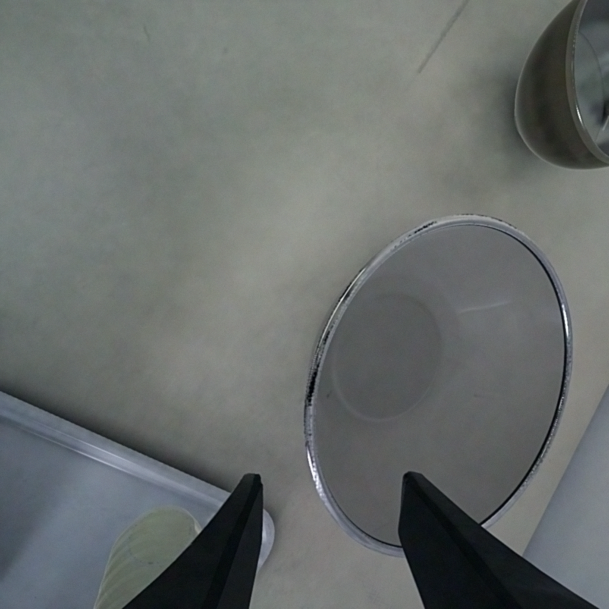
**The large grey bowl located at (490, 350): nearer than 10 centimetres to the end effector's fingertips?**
no

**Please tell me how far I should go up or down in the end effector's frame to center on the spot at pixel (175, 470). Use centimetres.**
Move 5.4 centimetres down.

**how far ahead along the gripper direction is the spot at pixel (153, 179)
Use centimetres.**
Approx. 9.8 centimetres.

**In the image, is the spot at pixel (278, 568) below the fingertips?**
Yes.

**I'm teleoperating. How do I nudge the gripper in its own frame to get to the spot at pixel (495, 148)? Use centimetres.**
Move 17.3 centimetres to the right, 19.4 centimetres up and 20.2 centimetres forward.

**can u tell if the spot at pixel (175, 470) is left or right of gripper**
Should be left.

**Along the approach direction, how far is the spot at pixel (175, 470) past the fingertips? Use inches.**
About 3.6 inches, forward only.

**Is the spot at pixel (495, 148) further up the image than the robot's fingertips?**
Yes.

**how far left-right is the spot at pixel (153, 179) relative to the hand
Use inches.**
It comes to 4.0 inches to the left.

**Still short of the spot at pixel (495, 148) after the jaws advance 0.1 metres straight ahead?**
yes

